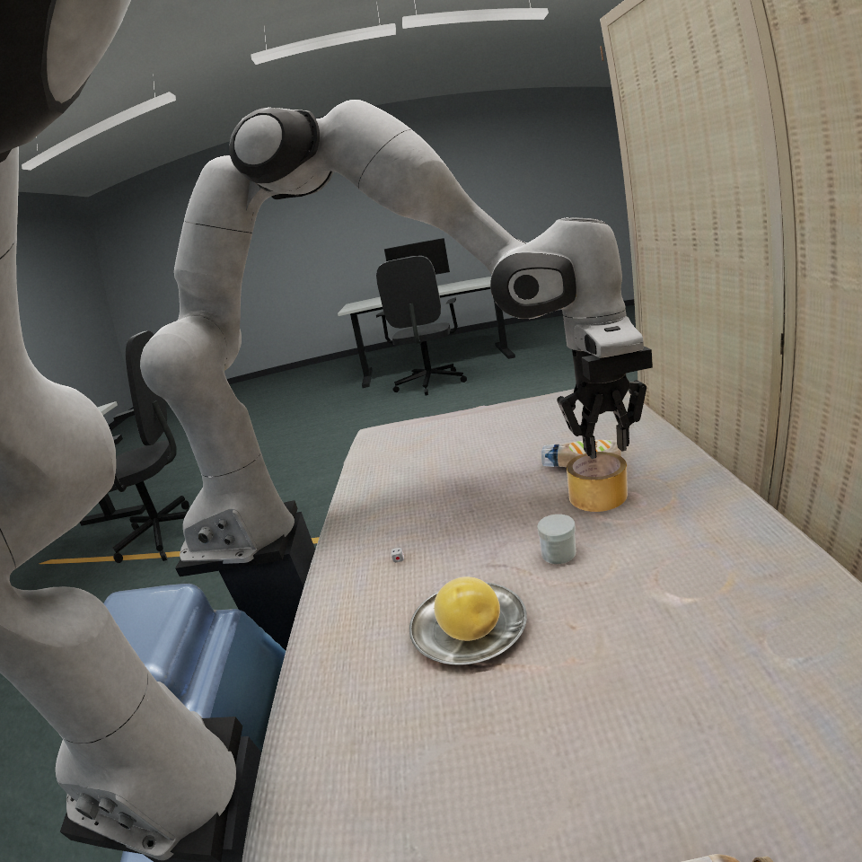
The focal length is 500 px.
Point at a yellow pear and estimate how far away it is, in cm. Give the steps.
Location: (466, 608)
Edges: (438, 623), (495, 594)
Apparent size = sqrt((495 - 438)^2 + (623 - 594)^2) = 64 px
True size ≈ 7.0 cm
Depth = focal length * true size / apparent size = 500 * 7.0 / 64 = 54.7 cm
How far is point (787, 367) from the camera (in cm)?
71.6
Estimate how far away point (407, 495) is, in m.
0.878
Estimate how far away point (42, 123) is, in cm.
7.8
